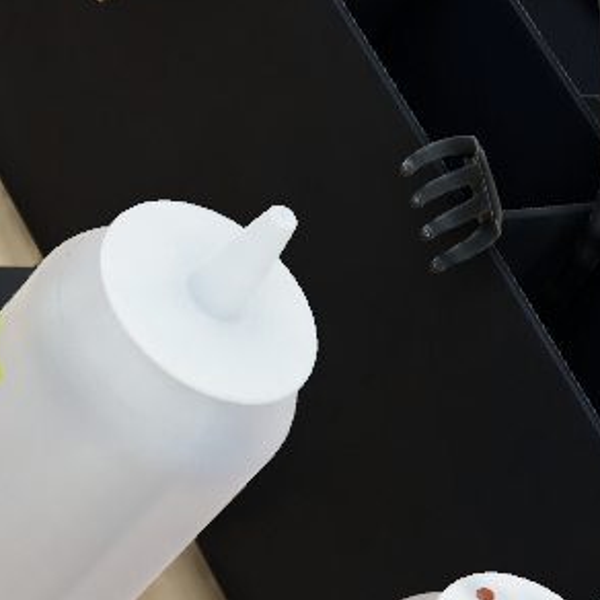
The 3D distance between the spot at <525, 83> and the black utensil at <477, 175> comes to 7.4 cm.
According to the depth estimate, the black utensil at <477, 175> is 55.2 cm from the camera.
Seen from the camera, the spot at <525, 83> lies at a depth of 62.2 cm.
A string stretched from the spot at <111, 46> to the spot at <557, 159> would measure 10.2 cm.
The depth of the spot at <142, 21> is 62.6 cm.
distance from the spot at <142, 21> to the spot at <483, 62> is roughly 7.6 cm
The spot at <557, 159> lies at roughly 61.7 cm from the camera.
